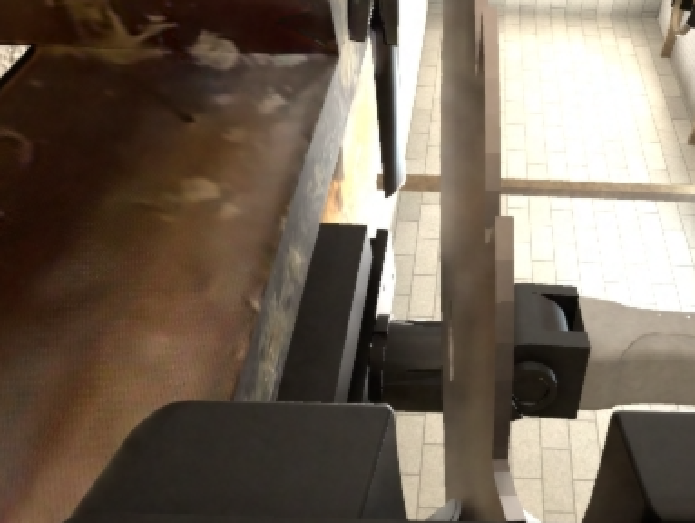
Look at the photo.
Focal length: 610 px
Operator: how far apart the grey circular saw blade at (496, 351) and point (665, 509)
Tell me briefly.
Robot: Just about 3.7 centimetres.
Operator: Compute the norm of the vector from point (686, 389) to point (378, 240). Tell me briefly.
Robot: ~24.2 centimetres
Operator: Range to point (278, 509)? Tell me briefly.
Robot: Its depth is about 4.3 centimetres.
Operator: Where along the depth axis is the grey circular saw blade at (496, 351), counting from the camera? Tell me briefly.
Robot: The depth is 7.6 centimetres.
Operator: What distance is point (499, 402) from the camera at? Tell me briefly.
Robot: I'd say 7.8 centimetres.
